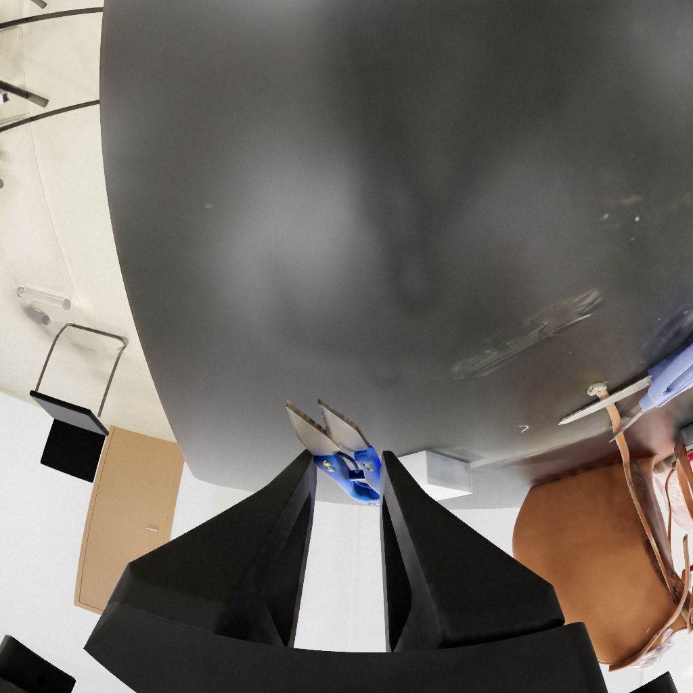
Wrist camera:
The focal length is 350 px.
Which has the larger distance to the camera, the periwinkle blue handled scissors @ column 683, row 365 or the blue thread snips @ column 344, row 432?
The periwinkle blue handled scissors.

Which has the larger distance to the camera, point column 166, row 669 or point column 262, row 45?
Point column 262, row 45.

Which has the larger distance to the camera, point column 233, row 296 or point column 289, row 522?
Point column 233, row 296.

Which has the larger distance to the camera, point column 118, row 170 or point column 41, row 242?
Point column 41, row 242.

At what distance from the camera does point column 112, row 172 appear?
Roughly 9.3 cm.

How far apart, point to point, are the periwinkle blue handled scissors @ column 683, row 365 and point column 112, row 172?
Roughly 29.3 cm.

